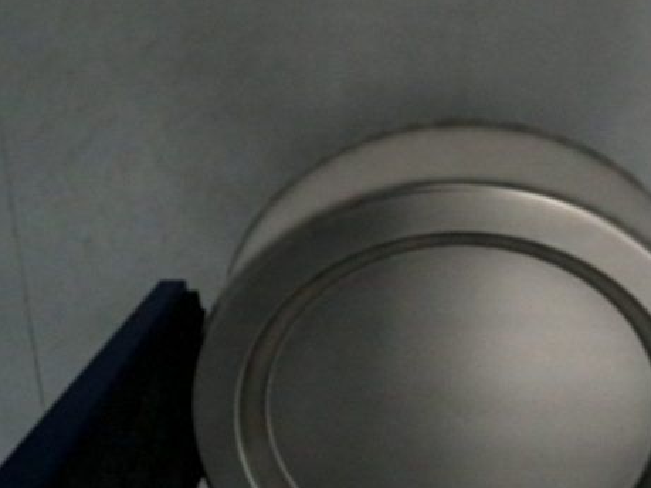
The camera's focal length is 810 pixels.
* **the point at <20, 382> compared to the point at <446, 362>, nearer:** the point at <446, 362>
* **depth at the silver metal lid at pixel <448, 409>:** 4.1 in
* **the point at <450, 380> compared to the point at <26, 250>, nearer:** the point at <450, 380>
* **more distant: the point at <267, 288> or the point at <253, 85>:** the point at <253, 85>
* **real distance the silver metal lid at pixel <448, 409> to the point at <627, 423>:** 0.9 in
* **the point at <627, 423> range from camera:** 4.0 in
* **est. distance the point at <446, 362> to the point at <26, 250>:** 4.7 in
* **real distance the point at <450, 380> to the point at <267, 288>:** 1.0 in
